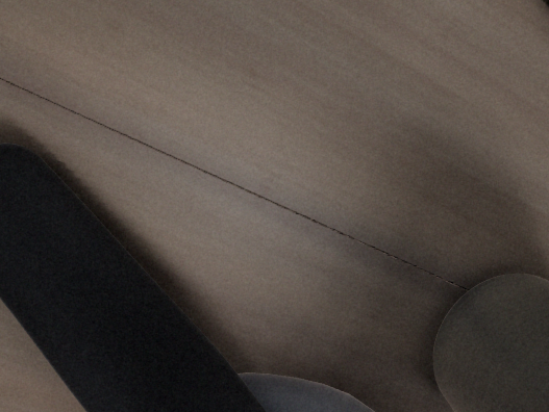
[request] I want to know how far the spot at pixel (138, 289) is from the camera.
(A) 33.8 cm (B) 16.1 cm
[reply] (B)
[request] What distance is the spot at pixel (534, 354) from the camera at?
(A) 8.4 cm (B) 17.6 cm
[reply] (B)
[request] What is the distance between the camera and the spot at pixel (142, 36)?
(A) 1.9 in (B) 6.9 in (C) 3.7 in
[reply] (B)
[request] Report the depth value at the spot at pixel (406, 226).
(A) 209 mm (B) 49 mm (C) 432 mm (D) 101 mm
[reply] (A)
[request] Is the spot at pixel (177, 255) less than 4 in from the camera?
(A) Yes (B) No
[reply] (B)
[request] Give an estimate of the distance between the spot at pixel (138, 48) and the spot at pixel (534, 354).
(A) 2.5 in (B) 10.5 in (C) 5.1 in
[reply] (C)
